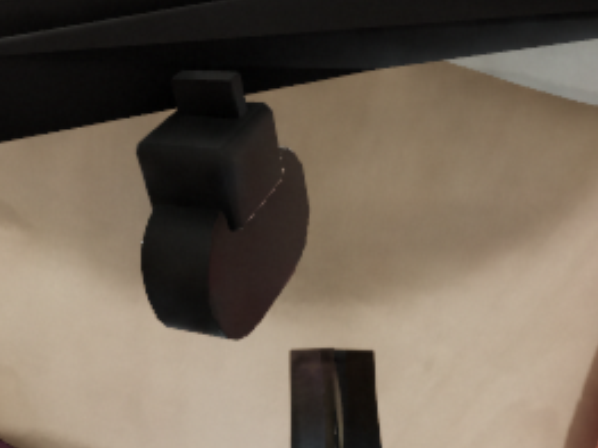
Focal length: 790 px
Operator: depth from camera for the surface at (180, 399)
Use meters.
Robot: 0.180m
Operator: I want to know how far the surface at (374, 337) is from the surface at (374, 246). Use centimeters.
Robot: 2.6cm
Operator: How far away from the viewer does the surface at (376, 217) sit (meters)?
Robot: 0.141m
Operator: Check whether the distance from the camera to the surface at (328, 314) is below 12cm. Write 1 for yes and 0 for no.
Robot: 0
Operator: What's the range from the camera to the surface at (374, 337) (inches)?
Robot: 6.4in
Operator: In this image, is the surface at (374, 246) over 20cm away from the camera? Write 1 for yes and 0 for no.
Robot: 0
